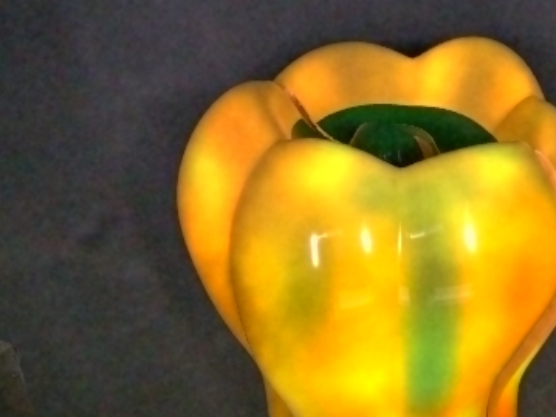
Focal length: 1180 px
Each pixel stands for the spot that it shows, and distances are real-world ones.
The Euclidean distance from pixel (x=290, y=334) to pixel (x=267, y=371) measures 9 mm.
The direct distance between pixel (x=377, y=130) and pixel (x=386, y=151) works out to 3 mm.
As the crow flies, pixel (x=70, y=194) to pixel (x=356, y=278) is 67 mm.
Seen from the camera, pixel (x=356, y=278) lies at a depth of 128 mm.
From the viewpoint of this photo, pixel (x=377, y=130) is 144 mm away.
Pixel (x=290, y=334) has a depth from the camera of 133 mm.
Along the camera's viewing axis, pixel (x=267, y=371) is 140 mm out.
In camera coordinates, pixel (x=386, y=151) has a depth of 143 mm.
